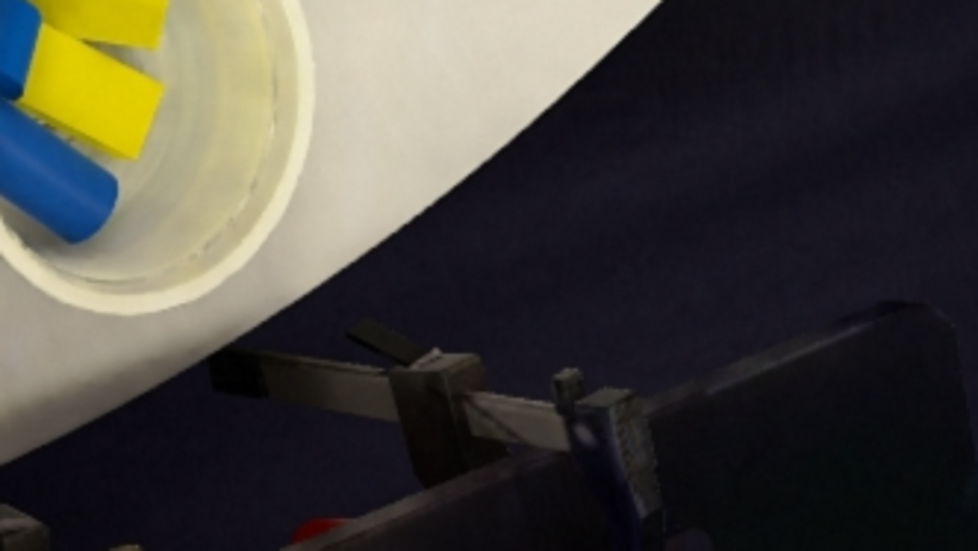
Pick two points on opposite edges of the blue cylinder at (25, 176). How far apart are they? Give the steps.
Actual span ≈ 2.9 cm
Edges: (9, 200), (55, 133)
Span in pixels = √((55 - 9)² + (200 - 133)²) = 81 px
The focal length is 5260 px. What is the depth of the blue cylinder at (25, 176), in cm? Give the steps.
Distance from the camera = focal length · actual span / span in pixels = 5260 · 2.9 / 81 = 188.3 cm
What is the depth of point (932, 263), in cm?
319.5
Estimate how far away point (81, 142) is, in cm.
190.2
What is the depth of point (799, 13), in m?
3.126
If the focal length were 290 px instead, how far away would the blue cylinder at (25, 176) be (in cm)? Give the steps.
Distance from the camera = focal length · actual span / span in pixels = 290 · 2.9 / 81 = 10.4 cm
